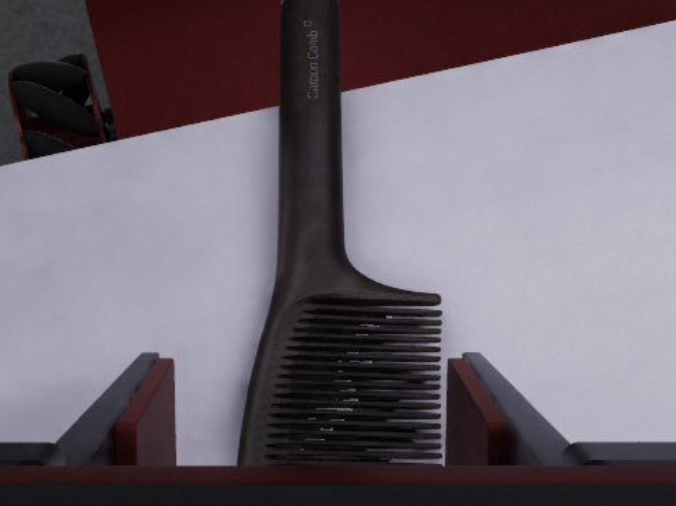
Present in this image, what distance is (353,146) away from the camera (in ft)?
0.979

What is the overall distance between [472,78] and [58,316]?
0.149 meters

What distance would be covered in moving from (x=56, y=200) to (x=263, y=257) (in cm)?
6.5

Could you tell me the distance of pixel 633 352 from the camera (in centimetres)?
26.6

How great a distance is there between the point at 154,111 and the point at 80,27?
0.562 meters

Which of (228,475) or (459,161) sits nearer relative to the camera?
(228,475)

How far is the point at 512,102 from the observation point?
309mm

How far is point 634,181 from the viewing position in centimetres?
29.6

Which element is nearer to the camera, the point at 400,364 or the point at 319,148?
the point at 400,364

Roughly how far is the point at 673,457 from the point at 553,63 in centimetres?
22.9

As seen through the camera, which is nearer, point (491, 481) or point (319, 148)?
point (491, 481)

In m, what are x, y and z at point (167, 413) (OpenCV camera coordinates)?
(-0.030, 0.029, 0.171)

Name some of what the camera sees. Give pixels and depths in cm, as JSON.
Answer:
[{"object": "dark brown comb", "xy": [297, 390], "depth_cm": 24.6}]

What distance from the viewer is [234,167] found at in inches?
11.52

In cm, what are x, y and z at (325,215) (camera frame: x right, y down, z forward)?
(-0.3, -1.0, 26.4)

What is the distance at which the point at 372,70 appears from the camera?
0.710m

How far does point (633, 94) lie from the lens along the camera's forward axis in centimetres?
31.3

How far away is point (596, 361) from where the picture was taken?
0.264m
